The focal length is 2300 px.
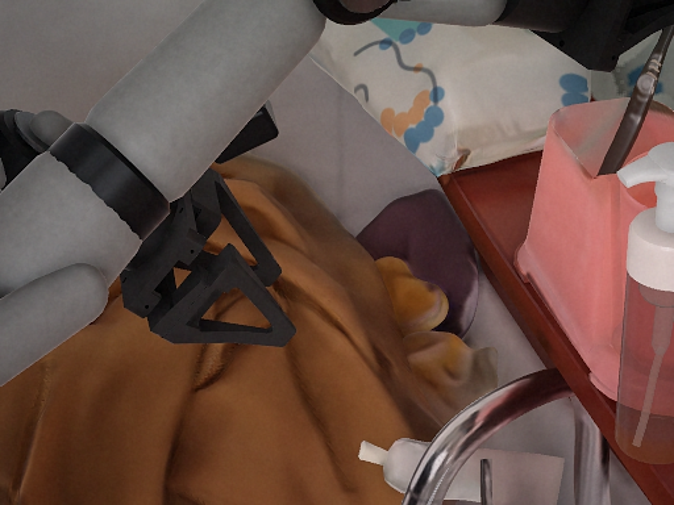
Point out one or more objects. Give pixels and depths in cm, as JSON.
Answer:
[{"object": "chrome tap lever", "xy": [487, 499], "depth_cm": 147.5}]

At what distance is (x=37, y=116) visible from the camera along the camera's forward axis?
1.304 meters

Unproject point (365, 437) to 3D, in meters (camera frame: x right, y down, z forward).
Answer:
(0.018, 0.121, 1.502)

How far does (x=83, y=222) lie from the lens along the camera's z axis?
1.083m

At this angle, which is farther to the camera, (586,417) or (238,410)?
(238,410)

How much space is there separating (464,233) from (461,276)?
0.119ft

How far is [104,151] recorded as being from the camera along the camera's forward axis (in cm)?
108.8

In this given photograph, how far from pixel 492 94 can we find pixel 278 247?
21.0 cm

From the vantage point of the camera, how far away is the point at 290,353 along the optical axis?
153.1 cm

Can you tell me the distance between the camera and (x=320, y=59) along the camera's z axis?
1.558 m

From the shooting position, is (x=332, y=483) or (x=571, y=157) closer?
(x=571, y=157)

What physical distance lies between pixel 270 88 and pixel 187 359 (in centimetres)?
41.4

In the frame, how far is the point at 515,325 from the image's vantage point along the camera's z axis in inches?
67.66

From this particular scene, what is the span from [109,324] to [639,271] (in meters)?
0.501

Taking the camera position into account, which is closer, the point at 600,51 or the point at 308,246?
the point at 600,51

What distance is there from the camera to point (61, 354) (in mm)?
1510

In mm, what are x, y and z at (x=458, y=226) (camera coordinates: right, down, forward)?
(93, -20, 1762)

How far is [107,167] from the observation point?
1.087 m
